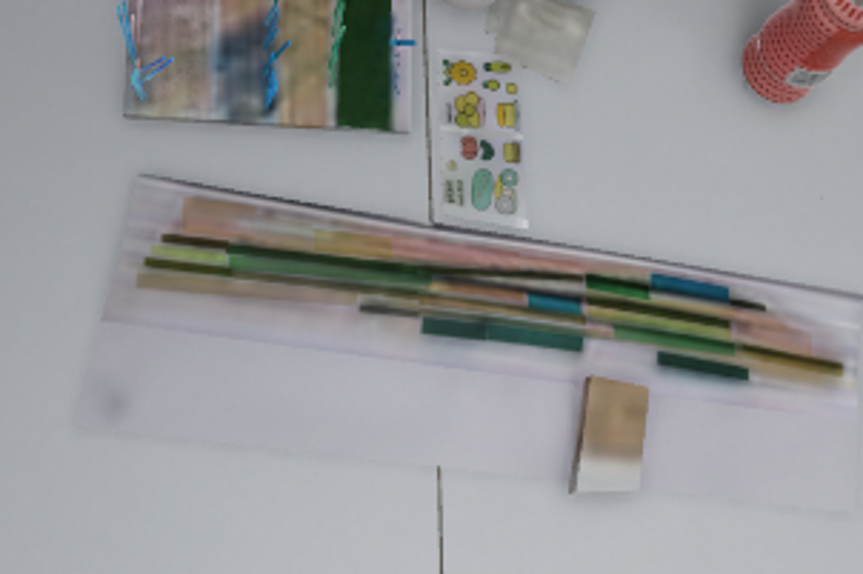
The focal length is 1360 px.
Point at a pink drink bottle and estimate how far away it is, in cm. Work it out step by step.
Pixel: (838, 1)
Edge pixels: (794, 0), (848, 54)
Apparent size = √((848 - 794)² + (54 - 0)²) = 76 px
Real size ≈ 5.8 cm
Depth = focal length · real size / apparent size = 1360 · 5.8 / 76 = 103.8 cm
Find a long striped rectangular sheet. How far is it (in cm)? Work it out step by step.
Pixel: (187, 312)
Edge pixels: (106, 299), (856, 384)
Apparent size = √((856 - 106)² + (384 - 299)²) = 755 px
Real size ≈ 58.6 cm
Depth = focal length · real size / apparent size = 1360 · 58.6 / 755 = 105.6 cm
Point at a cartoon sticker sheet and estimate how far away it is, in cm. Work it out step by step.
Pixel: (487, 87)
Edge pixels: (476, 51), (485, 222)
Apparent size = √((485 - 476)² + (222 - 51)²) = 171 px
Real size ≈ 14.3 cm
Depth = focal length · real size / apparent size = 1360 · 14.3 / 171 = 113.7 cm
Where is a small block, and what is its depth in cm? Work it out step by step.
Pixel: (598, 472)
Edge pixels: (603, 493), (616, 379)
Apparent size = √((616 - 603)² + (493 - 379)²) = 115 px
Real size ≈ 8.6 cm
Depth = focal length · real size / apparent size = 1360 · 8.6 / 115 = 101.7 cm
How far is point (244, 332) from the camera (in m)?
1.005
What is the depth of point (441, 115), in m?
1.079
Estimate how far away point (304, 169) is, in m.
1.049
